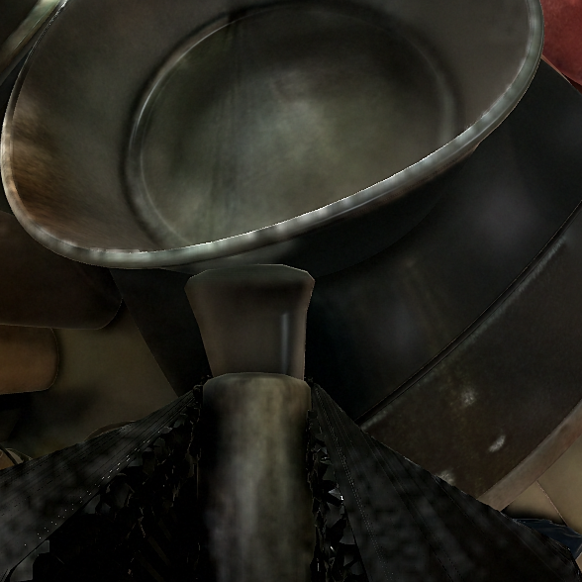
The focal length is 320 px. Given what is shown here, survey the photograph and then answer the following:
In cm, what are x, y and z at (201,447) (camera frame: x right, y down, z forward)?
(-1.9, 3.4, 6.3)

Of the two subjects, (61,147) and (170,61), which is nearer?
(61,147)

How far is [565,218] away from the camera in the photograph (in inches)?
4.30

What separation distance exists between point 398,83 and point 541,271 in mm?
110

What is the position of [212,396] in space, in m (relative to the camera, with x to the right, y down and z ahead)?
(-0.017, 0.023, 0.065)

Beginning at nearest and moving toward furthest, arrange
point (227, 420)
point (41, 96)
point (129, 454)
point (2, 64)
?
1. point (129, 454)
2. point (227, 420)
3. point (41, 96)
4. point (2, 64)

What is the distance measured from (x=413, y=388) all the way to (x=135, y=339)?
7.68 inches

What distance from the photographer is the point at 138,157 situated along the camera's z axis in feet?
0.509

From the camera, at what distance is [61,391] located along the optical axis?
0.774ft

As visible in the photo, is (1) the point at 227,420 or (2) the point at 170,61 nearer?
(1) the point at 227,420

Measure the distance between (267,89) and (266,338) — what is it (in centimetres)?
13.4

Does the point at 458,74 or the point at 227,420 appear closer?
the point at 227,420

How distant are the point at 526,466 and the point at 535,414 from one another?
0.026 m

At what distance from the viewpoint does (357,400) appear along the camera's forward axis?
0.401 feet

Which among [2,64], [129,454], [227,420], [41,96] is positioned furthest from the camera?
[2,64]

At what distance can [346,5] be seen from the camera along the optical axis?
0.134 metres

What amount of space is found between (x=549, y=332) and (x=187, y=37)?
253 mm

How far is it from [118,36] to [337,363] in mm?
199

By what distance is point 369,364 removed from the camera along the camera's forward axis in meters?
0.123

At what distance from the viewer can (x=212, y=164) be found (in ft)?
0.475

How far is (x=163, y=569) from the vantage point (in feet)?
0.148

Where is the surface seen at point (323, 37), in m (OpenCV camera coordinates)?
(0.017, -0.139, 0.138)

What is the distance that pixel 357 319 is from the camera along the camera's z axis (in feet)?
0.415
